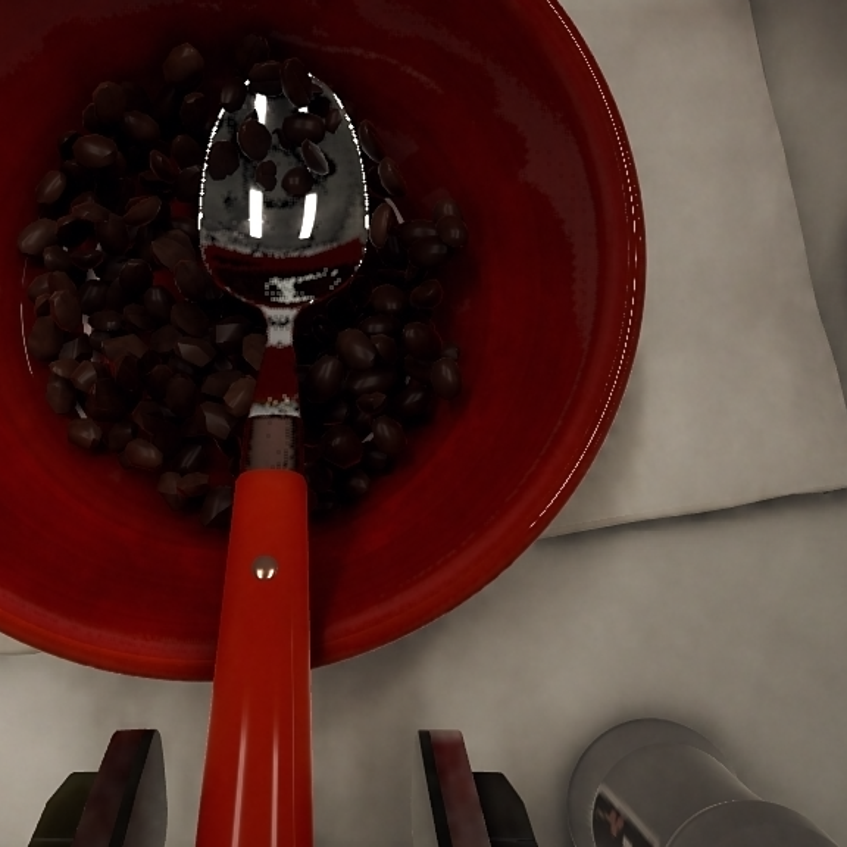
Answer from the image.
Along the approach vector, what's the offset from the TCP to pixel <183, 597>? 0.037 meters
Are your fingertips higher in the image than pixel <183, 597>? no
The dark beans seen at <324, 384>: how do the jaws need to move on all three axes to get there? right 0.005 meters, up 0.041 meters and forward 0.076 meters
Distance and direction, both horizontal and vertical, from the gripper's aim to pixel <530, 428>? right 0.046 meters and up 0.040 meters
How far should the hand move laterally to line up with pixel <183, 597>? left 0.023 meters
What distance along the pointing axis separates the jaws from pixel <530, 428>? 0.047 meters
